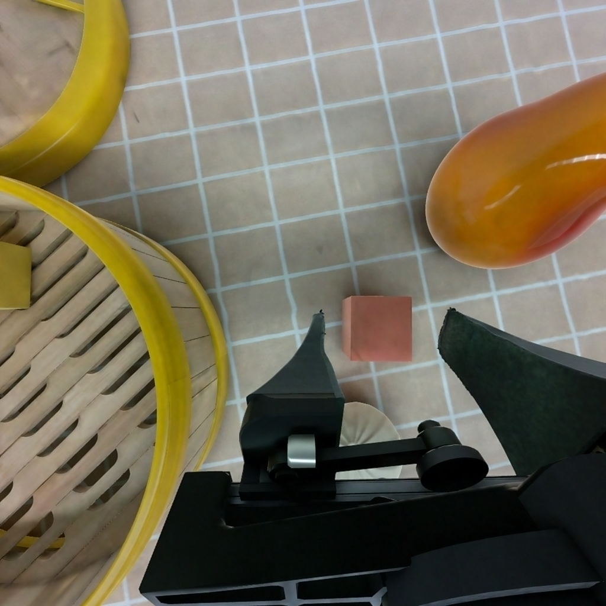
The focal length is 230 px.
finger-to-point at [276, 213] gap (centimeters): 10.6
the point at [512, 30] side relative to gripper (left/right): right
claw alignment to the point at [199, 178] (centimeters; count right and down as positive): (-11.5, -7.2)
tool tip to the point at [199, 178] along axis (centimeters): 8.2
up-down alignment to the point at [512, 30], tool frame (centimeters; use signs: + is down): -16.9
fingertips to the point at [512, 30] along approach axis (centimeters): 13.9
